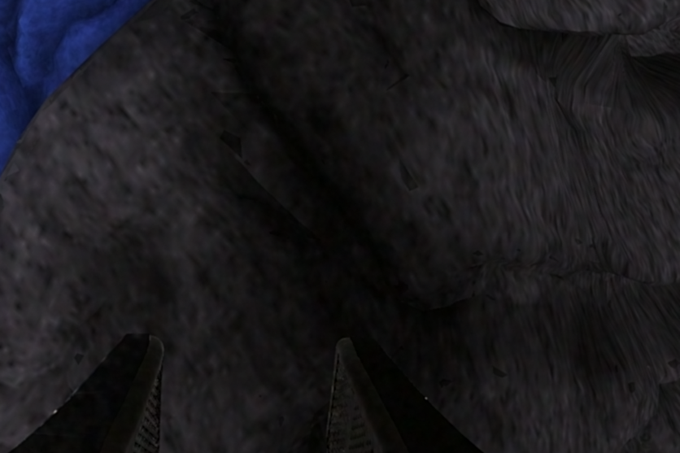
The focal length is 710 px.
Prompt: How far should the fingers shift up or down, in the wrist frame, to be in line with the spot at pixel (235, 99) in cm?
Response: up 4.1cm

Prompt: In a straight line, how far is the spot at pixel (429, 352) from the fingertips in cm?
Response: about 4.5cm

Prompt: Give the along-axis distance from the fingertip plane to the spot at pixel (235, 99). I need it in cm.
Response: about 3.9cm

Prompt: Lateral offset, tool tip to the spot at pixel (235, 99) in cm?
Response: left 0.2cm

